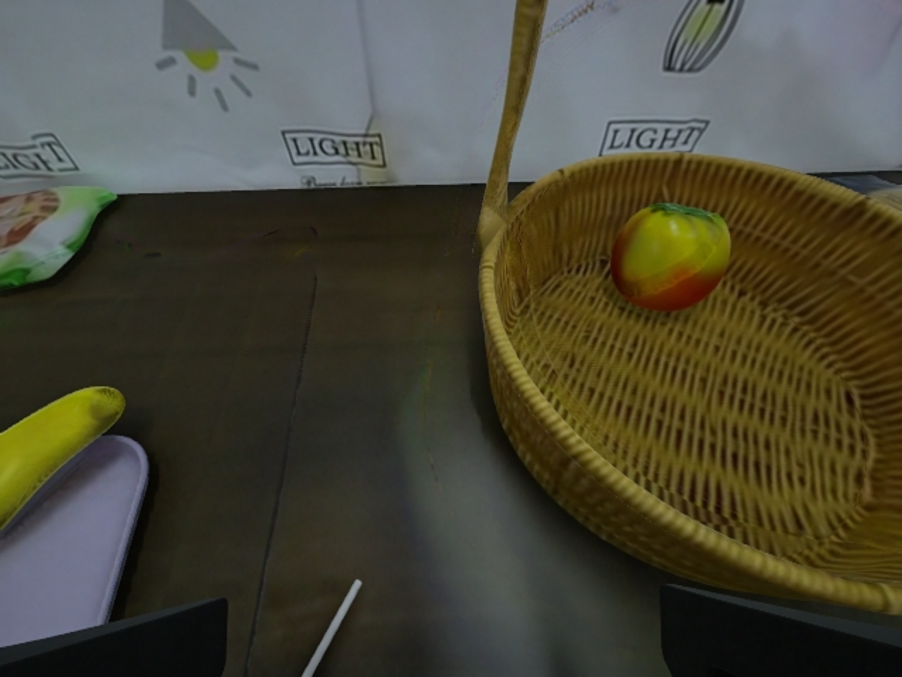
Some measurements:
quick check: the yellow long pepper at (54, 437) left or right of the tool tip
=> The yellow long pepper at (54, 437) is positioned to the gripper's left.
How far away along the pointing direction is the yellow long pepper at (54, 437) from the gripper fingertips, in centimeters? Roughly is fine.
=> In the pointing direction, the distance still to close between the jaws and the yellow long pepper at (54, 437) is 12 centimeters.
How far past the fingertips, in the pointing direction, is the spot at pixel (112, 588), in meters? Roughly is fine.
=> In the gripper's forward direction, the gap from the tips to the spot at pixel (112, 588) measures 0.10 meters.
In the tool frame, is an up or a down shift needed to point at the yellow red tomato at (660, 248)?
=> To aim directly at the yellow red tomato at (660, 248), the end effector must shift, in its own frame, up.
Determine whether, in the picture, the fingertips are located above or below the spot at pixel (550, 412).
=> In the picture, the fingertips are below the spot at pixel (550, 412).
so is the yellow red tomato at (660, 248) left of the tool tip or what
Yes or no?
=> No.
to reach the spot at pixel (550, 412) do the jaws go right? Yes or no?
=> Yes.
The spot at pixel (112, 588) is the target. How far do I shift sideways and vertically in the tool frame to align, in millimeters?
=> Aligning the claw with the spot at pixel (112, 588) in the gripper frame takes 152 millimeters left and 48 millimeters down.
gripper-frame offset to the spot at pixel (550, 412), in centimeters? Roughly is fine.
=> Measured from the fingertips in the gripper frame, the spot at pixel (550, 412) lies 4 centimeters right, 4 centimeters up and 7 centimeters forward.
